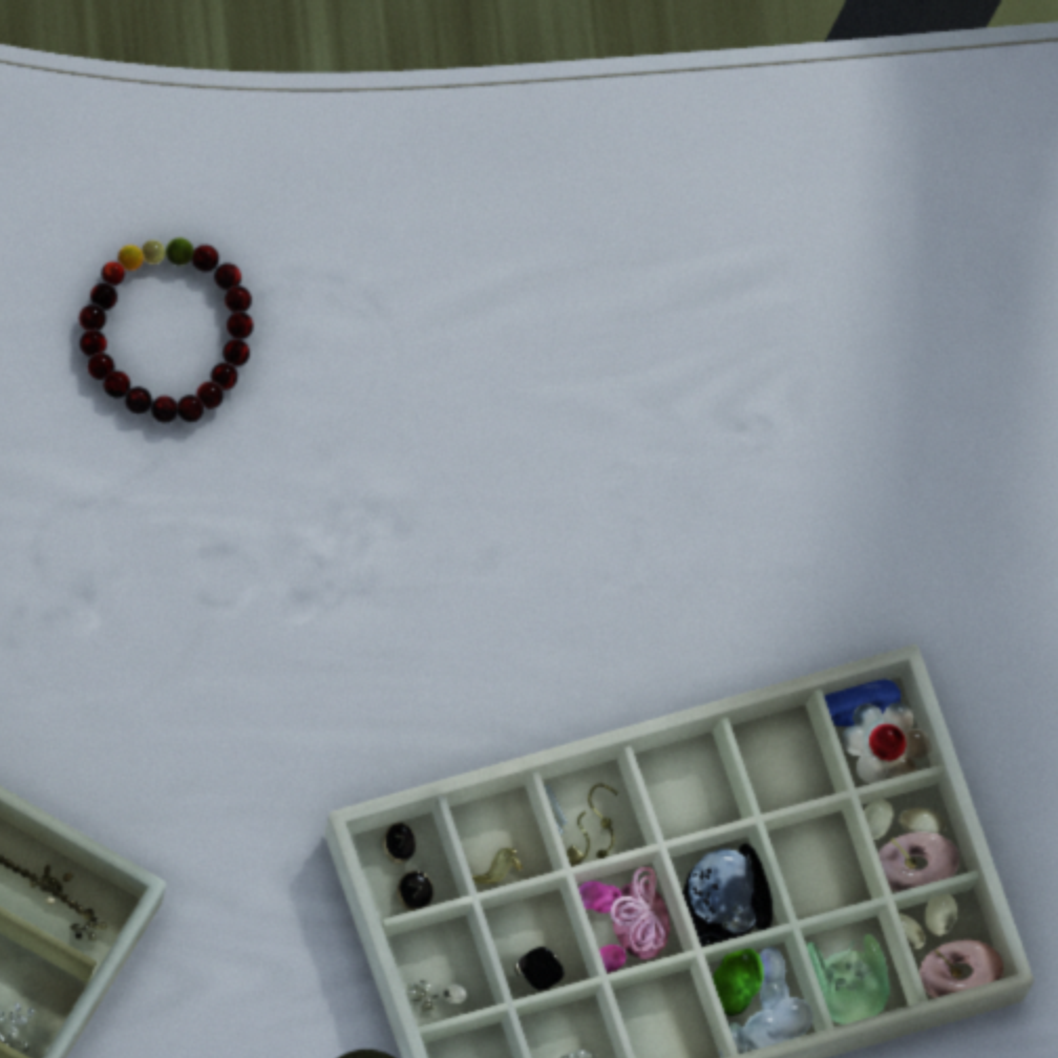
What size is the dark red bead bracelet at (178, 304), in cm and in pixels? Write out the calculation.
Actual span ≈ 7.1 cm
Edges: (127, 408), (209, 245)
Span in the image = √((209 - 127)² + (408 - 245)²) = 182 px
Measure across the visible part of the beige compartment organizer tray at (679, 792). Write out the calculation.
Actual span ≈ 23.7 cm
Edges: (380, 991), (977, 820)
Span in the image = √((977 - 380)² + (991 - 820)²) = 621 px
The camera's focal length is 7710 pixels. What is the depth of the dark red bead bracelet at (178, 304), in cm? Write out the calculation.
Distance from the camera = focal length · actual span / span in the image = 7710 · 7.1 / 182 = 300.8 cm
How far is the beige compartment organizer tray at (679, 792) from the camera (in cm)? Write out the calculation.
Distance from the camera = focal length · actual span / span in the image = 7710 · 23.7 / 621 = 294.2 cm
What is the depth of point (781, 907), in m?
2.842
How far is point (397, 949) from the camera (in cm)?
283.7
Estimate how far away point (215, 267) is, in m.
2.898
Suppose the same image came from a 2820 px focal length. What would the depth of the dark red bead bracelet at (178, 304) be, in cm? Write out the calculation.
Distance from the camera = focal length · actual span / span in the image = 2820 · 7.1 / 182 = 110.0 cm
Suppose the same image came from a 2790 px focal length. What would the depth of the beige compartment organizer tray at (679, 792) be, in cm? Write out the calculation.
Distance from the camera = focal length · actual span / span in the image = 2790 · 23.7 / 621 = 106.5 cm
